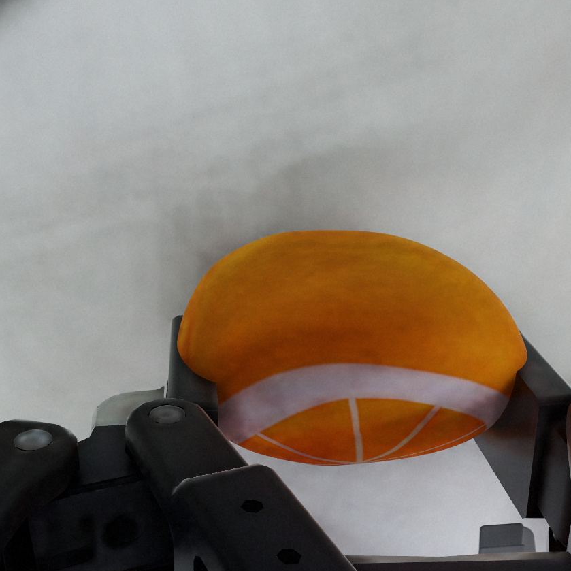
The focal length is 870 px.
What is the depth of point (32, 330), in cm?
20.3
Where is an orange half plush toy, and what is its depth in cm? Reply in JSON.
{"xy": [375, 390], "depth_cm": 13.3}
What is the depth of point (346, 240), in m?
0.143
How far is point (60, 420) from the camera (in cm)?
21.1
